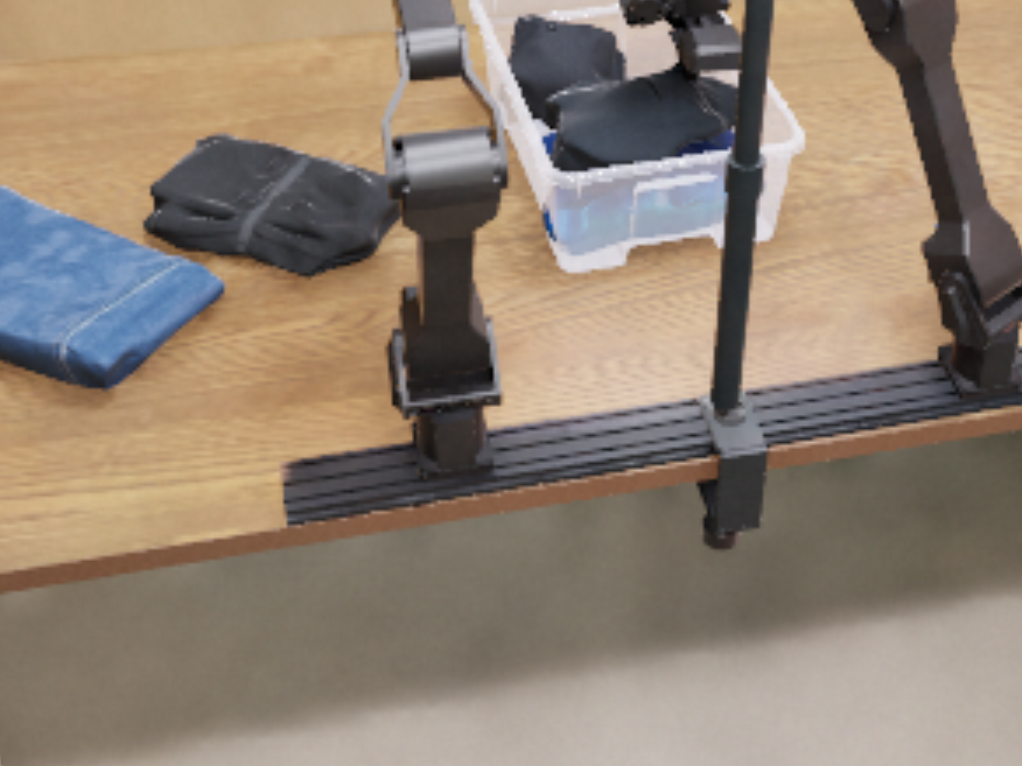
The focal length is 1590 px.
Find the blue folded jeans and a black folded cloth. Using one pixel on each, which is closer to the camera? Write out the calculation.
Blue folded jeans: pixel (64, 299), depth ≈ 149.7 cm
Black folded cloth: pixel (246, 201), depth ≈ 164.8 cm
Depths: 149.7 < 164.8
Answer: blue folded jeans
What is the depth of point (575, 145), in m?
1.59
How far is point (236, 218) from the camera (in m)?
1.62
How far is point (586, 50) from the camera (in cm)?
180.3
